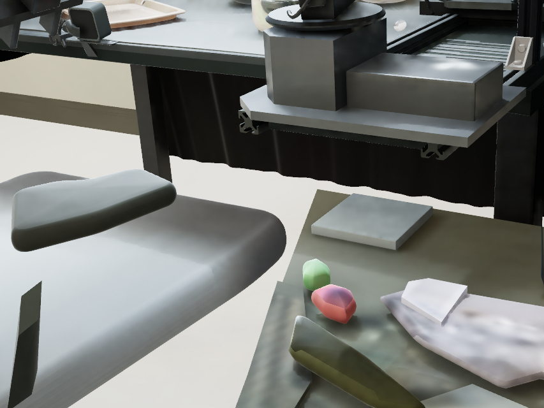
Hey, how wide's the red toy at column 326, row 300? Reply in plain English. Best guess: 0.033 m.
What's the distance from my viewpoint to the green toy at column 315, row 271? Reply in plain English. I'd say 0.858 m.
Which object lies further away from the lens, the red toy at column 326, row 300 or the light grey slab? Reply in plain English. The light grey slab is the farther one.
